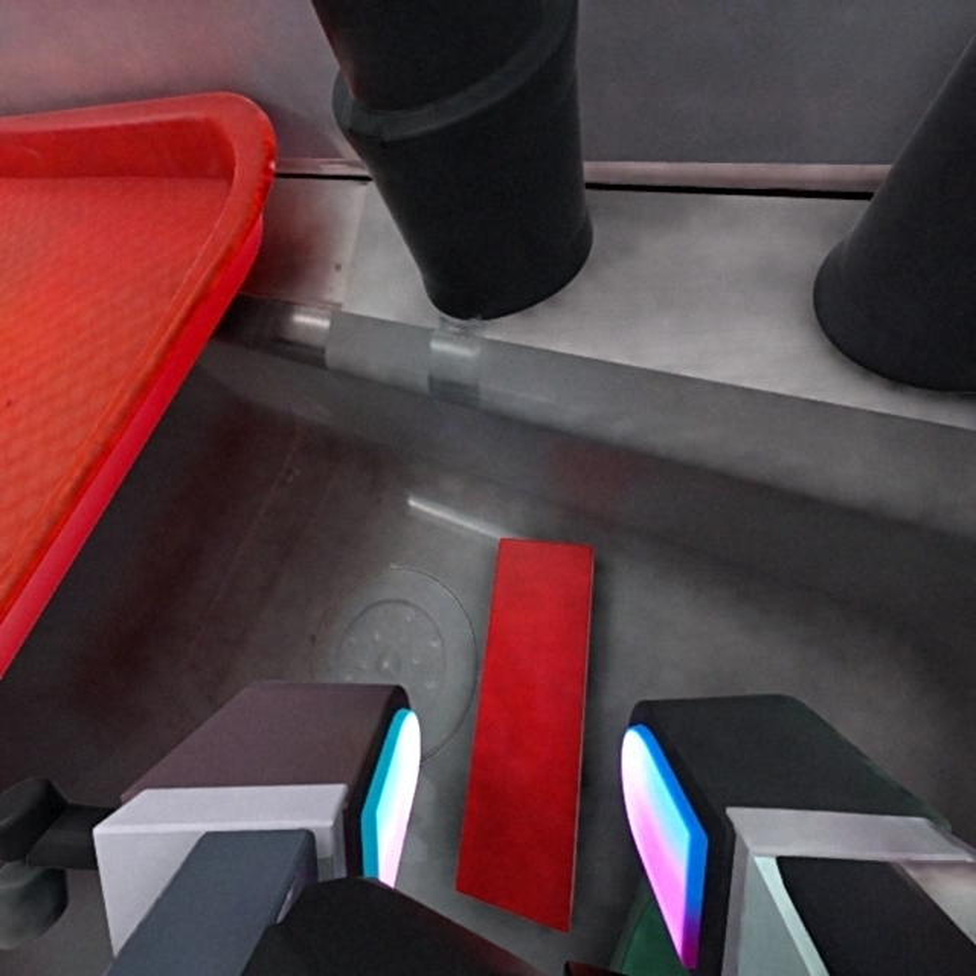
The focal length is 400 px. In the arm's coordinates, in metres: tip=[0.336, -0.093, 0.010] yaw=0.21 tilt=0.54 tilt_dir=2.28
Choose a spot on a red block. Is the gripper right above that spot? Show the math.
Red block: pixel (536, 577)
Where the gripper would land: (541, 691)
Offset right in the picture ≈ -0.001 m
Offset up in the picture ≈ 0.030 m
Picture right, in the arm's axes = (cos(yaw), sin(yaw)) = (cos(0.21), sin(0.21)) = (0.978, 0.208)
Picture up, in the arm's axes = (-sin(yaw), cos(yaw)) = (-0.208, 0.978)
Move = offset right · picture right + offset up · picture up = -0.001 · (0.978, 0.208) + 0.030 · (-0.208, 0.978) = (-0.007, 0.029) m
Target = tip + move = (0.336, -0.093) + (-0.007, 0.029) = (0.329, -0.064) m
Distance to move = √((-0.007)² + 0.029²) = 0.030 m
Lined up (within 0.02 m)? 0.030 ≥ 0.02, so no
